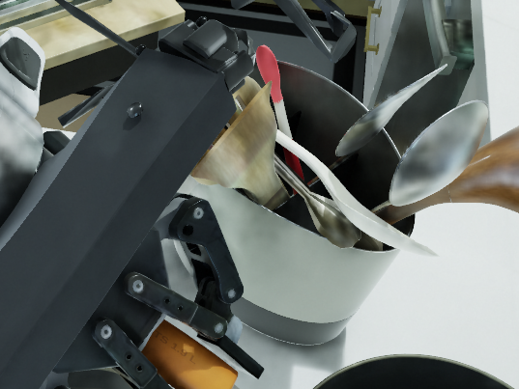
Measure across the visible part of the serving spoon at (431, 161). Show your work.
Actual size ≈ 7.0 cm
Edges: (389, 204), (487, 106)
Size in the image = √((487 - 389)² + (204 - 106)²) = 139 px
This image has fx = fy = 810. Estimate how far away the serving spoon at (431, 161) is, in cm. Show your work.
Depth = focal length × actual size / size in the image = 810 × 7.0 / 139 = 40.8 cm
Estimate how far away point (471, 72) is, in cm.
93.4
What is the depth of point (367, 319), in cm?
64.2
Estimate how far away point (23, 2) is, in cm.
113.8
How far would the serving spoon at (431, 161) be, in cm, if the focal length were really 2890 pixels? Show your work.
Depth = focal length × actual size / size in the image = 2890 × 7.0 / 139 = 145.5 cm
